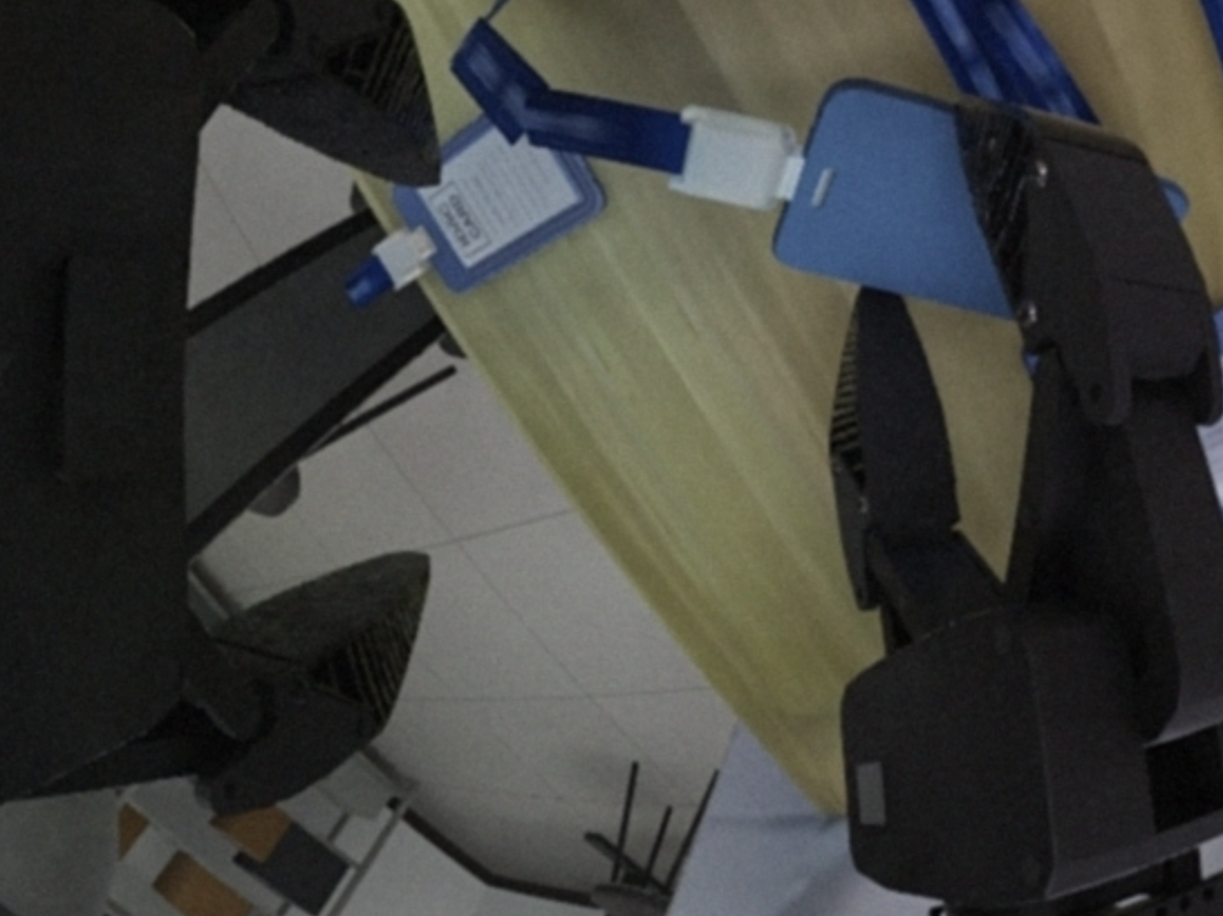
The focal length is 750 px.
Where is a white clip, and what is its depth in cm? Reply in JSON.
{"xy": [747, 146], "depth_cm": 18.4}
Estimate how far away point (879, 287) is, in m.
0.221
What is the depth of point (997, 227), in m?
0.133
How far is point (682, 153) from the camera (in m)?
0.194
